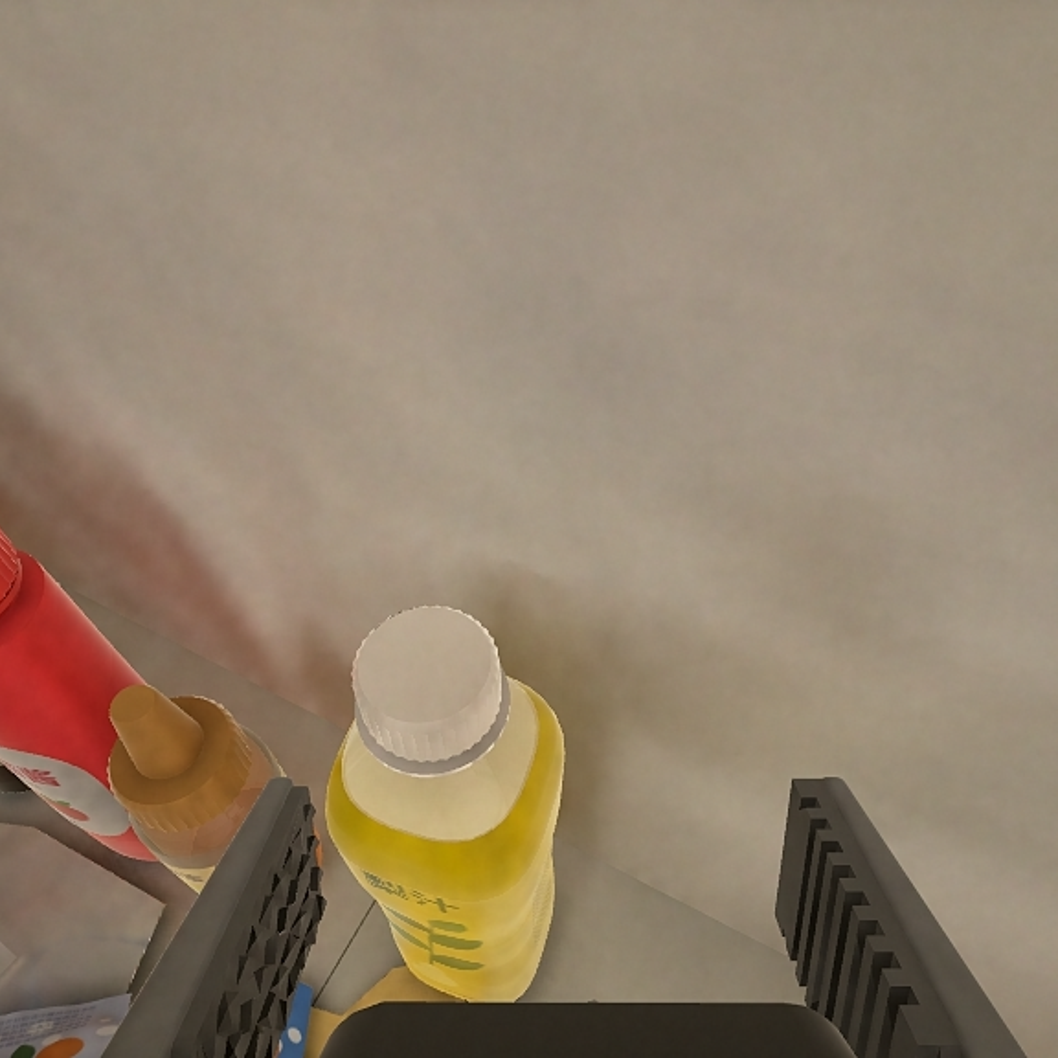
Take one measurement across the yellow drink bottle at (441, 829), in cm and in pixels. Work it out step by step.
True span ≈ 5.7 cm
Endpoints: (327, 821), (552, 837)
Apparent span = √((552 - 327)² + (837 - 821)²) = 226 px
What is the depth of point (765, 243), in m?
0.11
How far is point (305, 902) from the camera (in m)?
0.10
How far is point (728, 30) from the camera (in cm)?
9.8
